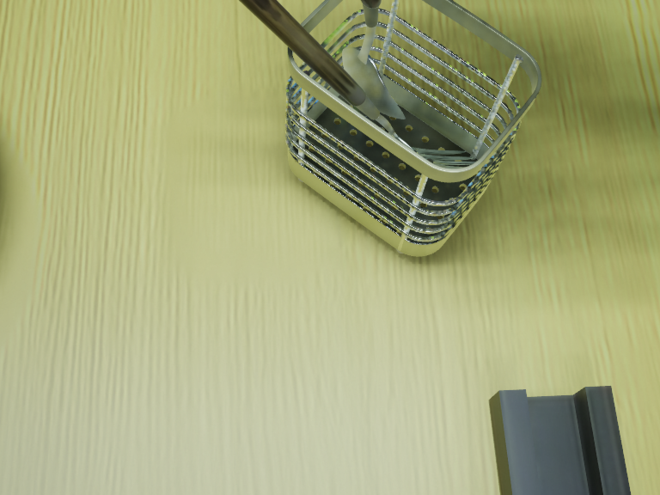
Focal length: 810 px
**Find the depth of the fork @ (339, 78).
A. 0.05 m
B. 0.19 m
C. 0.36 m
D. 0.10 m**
C

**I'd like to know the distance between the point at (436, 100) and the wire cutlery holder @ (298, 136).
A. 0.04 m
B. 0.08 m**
B

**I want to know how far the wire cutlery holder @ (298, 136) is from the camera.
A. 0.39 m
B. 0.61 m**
A

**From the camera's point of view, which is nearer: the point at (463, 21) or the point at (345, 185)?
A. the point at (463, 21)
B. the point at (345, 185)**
A

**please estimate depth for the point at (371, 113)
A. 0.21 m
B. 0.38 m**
B

